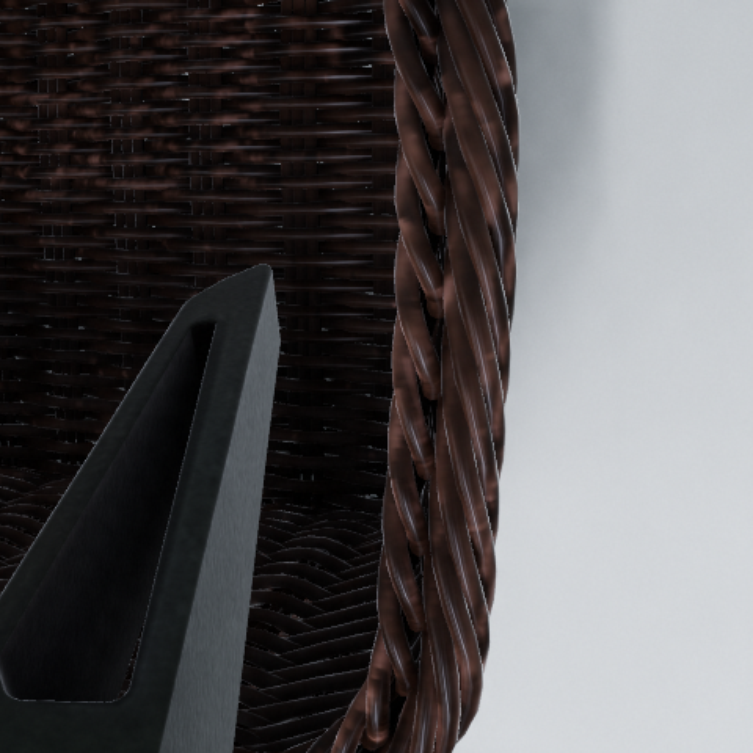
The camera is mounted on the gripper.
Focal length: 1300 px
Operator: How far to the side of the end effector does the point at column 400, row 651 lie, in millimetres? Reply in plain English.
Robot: The lateral shift required before the jaws line up with the point at column 400, row 651 is 13 mm left.
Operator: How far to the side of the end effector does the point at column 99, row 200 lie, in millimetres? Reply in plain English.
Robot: The lateral shift required before the jaws line up with the point at column 99, row 200 is 87 mm left.
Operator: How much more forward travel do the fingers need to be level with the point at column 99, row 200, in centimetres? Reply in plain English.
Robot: Along the tool axis, the point at column 99, row 200 sits beyond the tool tip by 15.4 cm.
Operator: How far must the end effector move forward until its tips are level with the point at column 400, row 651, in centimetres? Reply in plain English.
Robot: The remaining forward travel before the fingers are even with the point at column 400, row 651 is 1.4 cm.
